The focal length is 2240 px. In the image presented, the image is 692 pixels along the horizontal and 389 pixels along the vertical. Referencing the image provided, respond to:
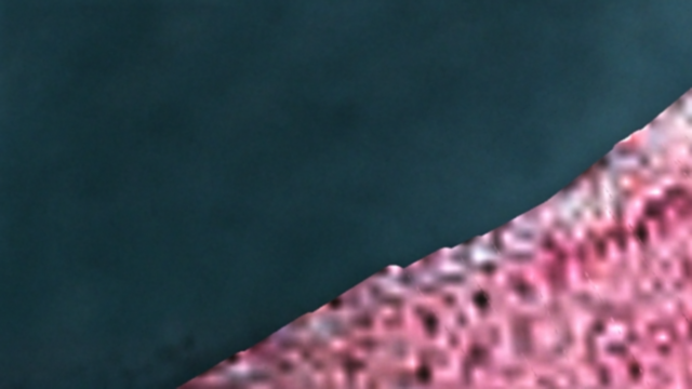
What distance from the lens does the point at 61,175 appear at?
501mm

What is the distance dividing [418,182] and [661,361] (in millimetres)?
67

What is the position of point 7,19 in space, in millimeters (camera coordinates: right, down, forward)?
(-78, -40, 515)

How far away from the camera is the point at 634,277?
1.620 ft

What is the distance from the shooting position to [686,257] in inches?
19.52

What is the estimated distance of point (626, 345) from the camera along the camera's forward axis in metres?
0.487

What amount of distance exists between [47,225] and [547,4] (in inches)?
4.99

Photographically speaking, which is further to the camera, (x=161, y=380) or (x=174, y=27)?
(x=174, y=27)

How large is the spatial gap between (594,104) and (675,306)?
0.170 ft

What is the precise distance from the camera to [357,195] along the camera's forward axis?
0.501 meters

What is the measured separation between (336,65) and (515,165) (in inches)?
1.86

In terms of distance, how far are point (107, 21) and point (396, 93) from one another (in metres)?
0.069

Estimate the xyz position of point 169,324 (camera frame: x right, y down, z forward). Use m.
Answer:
(-0.039, 0.028, 0.488)

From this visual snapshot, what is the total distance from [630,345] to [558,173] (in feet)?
0.143

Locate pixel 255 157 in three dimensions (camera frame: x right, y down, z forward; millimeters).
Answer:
(-20, -8, 504)

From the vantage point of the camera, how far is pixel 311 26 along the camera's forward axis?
0.517 m

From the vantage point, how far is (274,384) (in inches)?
18.96

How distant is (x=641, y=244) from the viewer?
0.497 m

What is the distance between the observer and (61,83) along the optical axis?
0.510 m

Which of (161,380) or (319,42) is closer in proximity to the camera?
(161,380)
